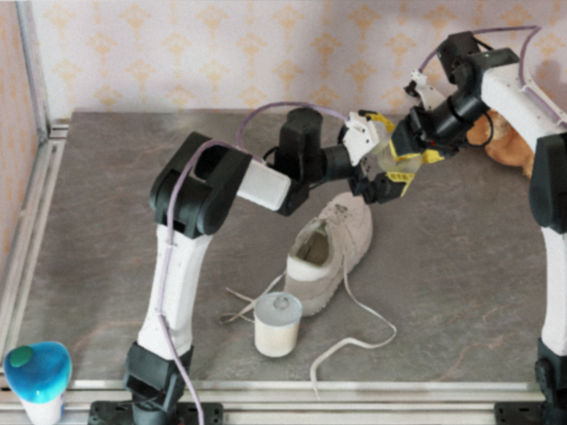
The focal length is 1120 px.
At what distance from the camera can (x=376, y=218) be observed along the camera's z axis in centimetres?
202.8

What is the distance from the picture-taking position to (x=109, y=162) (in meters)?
2.14

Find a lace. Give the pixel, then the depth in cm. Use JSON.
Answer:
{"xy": [244, 310], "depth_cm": 185.1}

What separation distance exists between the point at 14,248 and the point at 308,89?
2.157ft

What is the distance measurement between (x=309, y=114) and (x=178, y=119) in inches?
22.92

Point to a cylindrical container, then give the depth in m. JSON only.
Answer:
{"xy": [283, 326], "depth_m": 1.722}

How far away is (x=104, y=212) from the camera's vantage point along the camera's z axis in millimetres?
2036

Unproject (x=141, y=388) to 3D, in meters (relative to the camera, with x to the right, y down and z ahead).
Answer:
(-0.205, 0.254, 1.620)

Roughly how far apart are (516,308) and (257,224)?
48.2cm

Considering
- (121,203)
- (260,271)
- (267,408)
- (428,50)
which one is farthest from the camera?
(428,50)

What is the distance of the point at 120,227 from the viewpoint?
2007mm

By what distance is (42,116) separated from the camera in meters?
2.24

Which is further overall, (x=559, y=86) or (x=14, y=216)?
(x=559, y=86)

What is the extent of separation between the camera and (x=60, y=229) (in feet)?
6.57

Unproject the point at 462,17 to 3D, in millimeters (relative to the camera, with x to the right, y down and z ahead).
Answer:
(342, -373, 2135)

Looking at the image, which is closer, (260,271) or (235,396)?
(235,396)

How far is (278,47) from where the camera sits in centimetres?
218.0

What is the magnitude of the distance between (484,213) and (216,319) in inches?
21.50

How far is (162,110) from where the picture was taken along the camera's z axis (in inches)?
89.87
